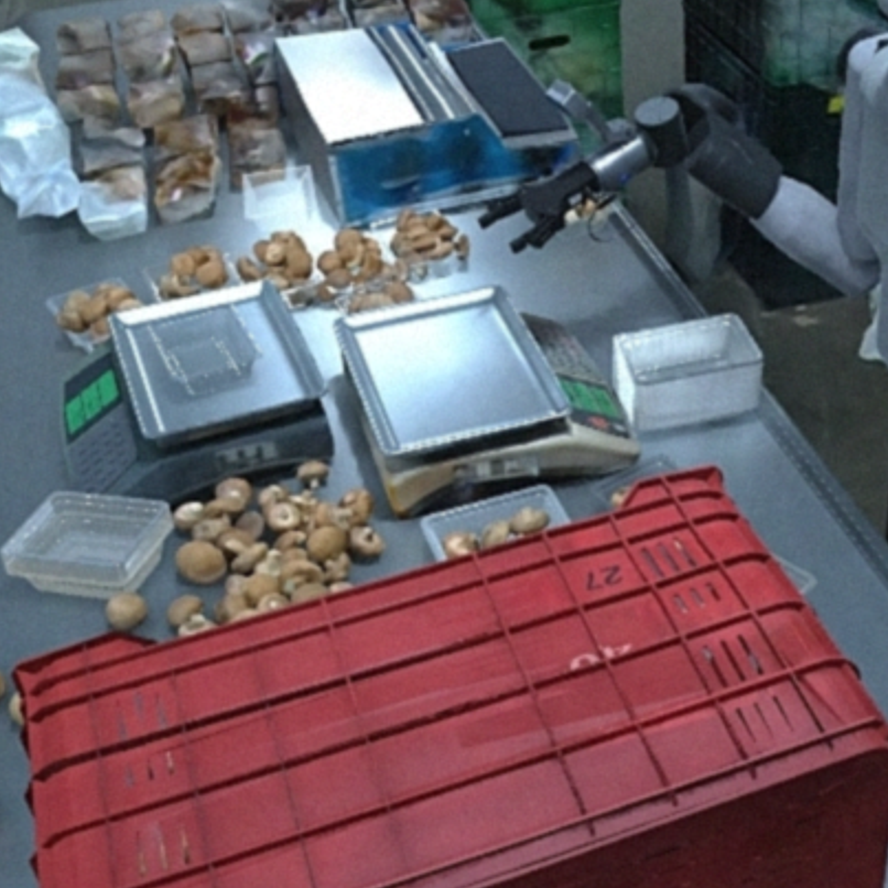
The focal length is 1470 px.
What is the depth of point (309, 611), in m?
1.15
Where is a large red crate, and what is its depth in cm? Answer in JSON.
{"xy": [283, 770], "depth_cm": 102.4}
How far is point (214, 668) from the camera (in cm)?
110.4
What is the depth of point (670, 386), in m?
1.90
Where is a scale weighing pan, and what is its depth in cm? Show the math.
Pixel: (428, 360)
Edge pixels: (357, 390), (539, 347)
Size in the image = √((539 − 357)² + (390 − 347)²) = 187 px
Real size ≈ 24.4 cm
Distance = focal length × real size / size in the image = 1470 × 24.4 / 187 = 191.8 cm
